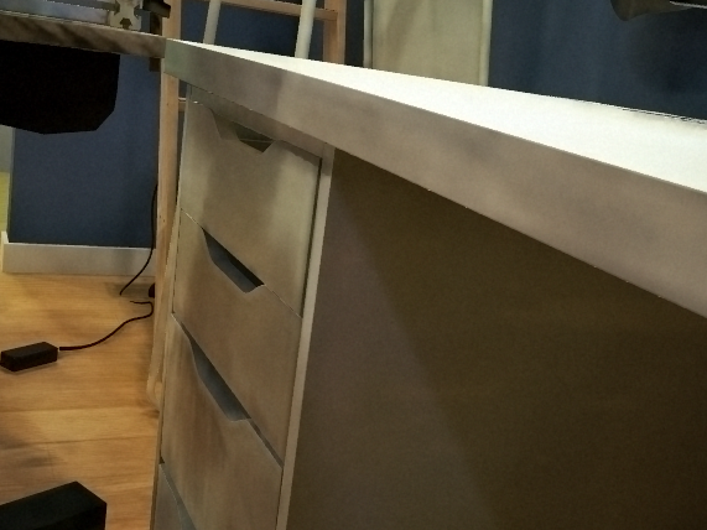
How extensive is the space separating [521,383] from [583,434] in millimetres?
83

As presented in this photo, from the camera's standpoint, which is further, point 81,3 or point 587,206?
point 81,3

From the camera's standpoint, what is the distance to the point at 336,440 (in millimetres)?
576

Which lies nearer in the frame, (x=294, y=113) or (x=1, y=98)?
(x=294, y=113)

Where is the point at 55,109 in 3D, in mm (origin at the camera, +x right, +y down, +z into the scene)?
(-326, -170, 956)

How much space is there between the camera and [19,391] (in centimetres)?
177.1

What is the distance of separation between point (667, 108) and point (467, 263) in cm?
82.4

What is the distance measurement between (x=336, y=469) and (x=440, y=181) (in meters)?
0.278

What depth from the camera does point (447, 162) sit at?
0.366 metres

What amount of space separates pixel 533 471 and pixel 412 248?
0.220 meters

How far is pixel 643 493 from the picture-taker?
0.718m

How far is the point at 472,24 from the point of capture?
4.693 feet

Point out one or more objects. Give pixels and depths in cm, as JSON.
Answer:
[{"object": "desk drawer", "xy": [253, 212], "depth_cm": 64.4}]

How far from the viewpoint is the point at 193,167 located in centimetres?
79.4

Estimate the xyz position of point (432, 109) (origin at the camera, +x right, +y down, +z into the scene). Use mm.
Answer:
(36, -70, 386)

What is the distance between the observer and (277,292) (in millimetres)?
594

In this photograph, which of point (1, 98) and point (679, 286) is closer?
point (679, 286)

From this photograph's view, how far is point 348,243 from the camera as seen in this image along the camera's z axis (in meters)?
0.539
